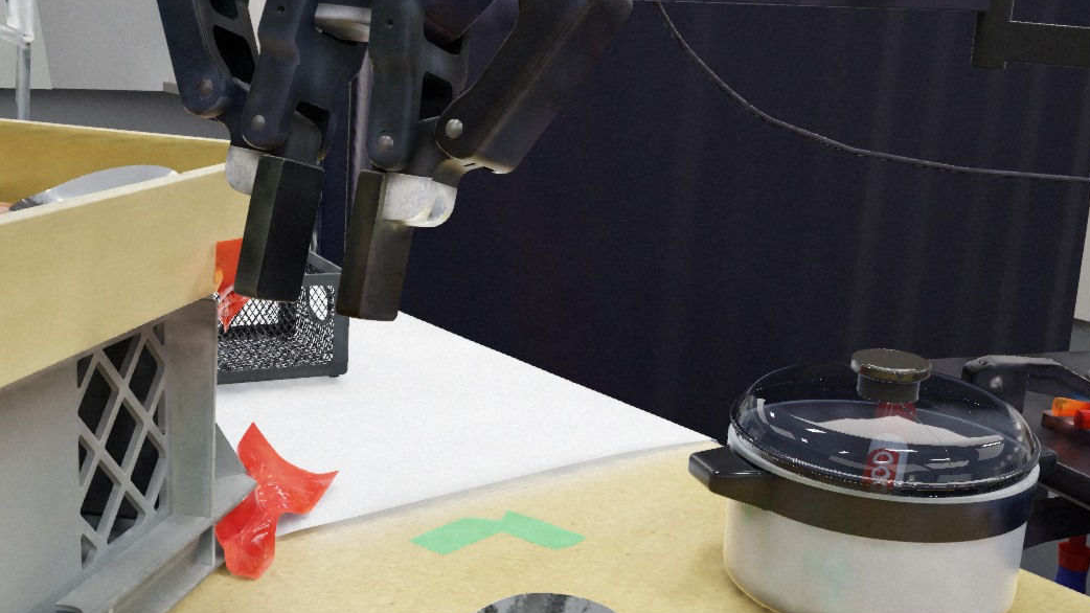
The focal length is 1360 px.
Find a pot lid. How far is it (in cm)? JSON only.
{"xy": [897, 414], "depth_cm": 51.8}
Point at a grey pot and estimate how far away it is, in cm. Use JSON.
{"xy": [953, 586], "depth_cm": 50.4}
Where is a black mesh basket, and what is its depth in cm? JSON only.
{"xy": [338, 342], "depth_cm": 78.0}
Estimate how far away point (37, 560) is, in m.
0.421
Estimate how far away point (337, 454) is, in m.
0.642
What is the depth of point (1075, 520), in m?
0.765
